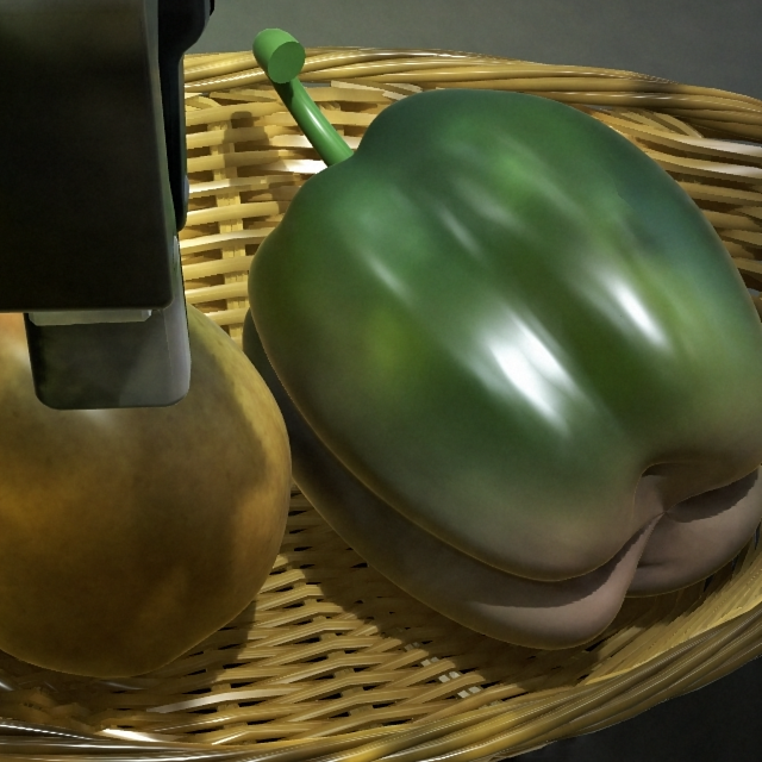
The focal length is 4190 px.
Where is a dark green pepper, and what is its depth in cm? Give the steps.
Pixel: (601, 400)
Edges: (494, 638), (514, 91)
Span in the image = sqrt((514 - 494)**2 + (638 - 91)**2) = 547 px
True span ~ 9.2 cm
Depth = focal length * true span / span in the image = 4190 * 9.2 / 547 = 70.5 cm
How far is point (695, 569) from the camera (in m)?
0.714
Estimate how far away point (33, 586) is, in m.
0.678
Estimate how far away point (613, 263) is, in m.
0.684
